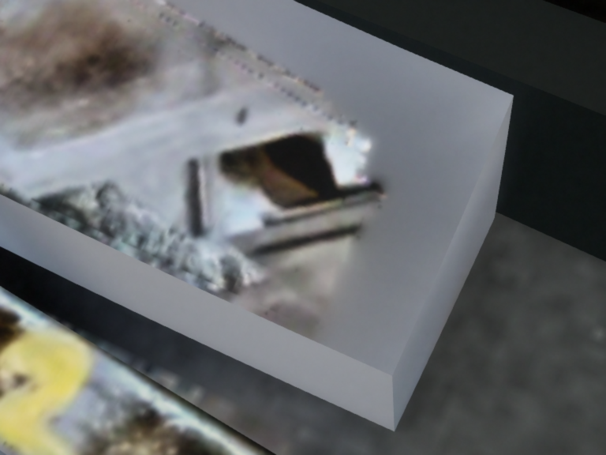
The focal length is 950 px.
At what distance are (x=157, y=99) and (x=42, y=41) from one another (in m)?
0.054

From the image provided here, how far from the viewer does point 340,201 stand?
0.319 m

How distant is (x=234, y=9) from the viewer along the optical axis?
0.349 meters

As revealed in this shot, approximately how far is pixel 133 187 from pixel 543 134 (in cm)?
14.6

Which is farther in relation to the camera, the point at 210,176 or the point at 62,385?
the point at 210,176

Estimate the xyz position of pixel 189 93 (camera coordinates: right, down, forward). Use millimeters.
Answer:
(-41, -48, 341)

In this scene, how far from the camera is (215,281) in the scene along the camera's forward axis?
318 millimetres

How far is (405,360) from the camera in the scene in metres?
0.311

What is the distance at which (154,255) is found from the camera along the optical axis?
0.324 meters

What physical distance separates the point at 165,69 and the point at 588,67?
0.149m

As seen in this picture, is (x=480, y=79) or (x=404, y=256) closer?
(x=404, y=256)

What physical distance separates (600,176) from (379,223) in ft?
0.281

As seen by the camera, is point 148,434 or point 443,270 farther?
point 443,270

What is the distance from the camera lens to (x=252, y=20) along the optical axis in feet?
1.135

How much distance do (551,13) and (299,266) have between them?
0.424ft

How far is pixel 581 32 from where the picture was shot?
333 mm

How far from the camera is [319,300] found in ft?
1.018

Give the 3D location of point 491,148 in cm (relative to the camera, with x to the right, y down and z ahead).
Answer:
(6.3, -2.6, 31.5)

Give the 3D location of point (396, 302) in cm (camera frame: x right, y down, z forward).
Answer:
(3.0, 2.4, 30.6)

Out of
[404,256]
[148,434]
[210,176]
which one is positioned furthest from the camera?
[210,176]

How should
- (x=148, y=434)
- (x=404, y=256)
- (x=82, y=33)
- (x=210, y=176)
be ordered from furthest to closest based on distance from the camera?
1. (x=82, y=33)
2. (x=210, y=176)
3. (x=404, y=256)
4. (x=148, y=434)

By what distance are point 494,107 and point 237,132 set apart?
8.9cm

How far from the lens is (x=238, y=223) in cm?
32.3
